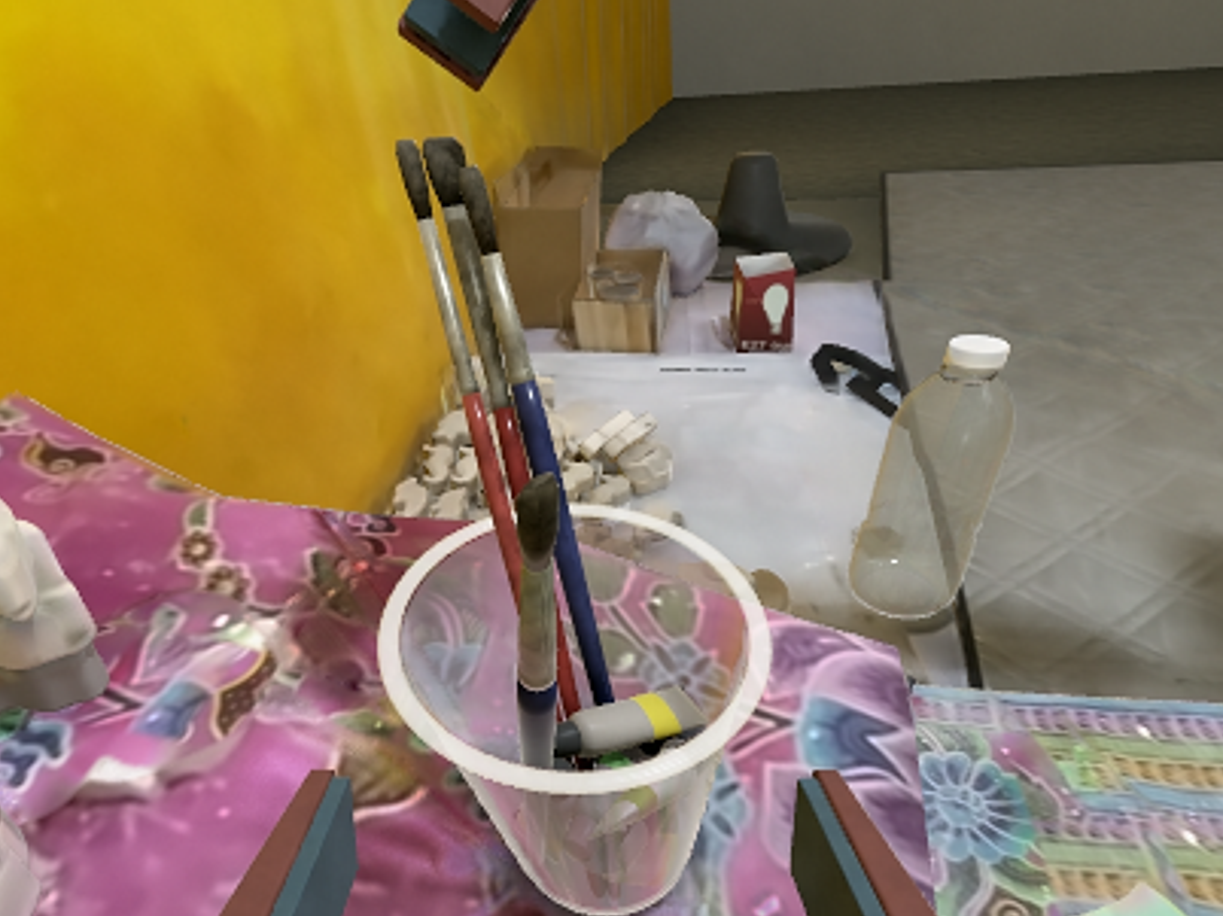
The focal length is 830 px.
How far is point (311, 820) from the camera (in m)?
0.132
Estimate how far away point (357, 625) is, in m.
0.267
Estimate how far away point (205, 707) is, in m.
0.242
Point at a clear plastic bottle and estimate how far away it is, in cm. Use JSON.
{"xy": [968, 445], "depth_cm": 60.0}
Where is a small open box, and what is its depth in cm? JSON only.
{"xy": [609, 290], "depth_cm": 123.7}
